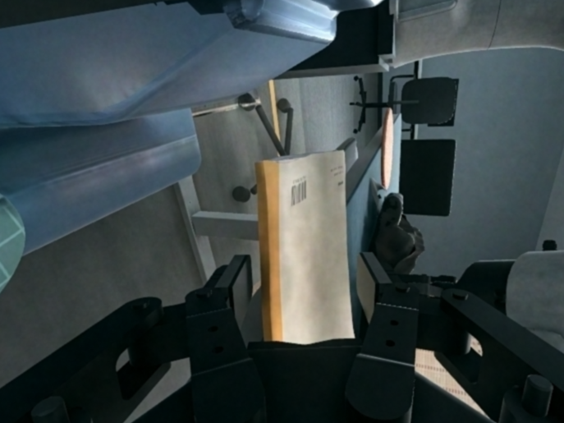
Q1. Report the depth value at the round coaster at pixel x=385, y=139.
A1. The depth is 52.6 centimeters.

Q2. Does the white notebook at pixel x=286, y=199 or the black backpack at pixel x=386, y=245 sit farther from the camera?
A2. The black backpack, by depth.

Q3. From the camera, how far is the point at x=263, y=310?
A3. It's about 14.7 centimeters away.

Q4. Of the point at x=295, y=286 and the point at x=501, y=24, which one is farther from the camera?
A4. I'd go with the point at x=501, y=24.

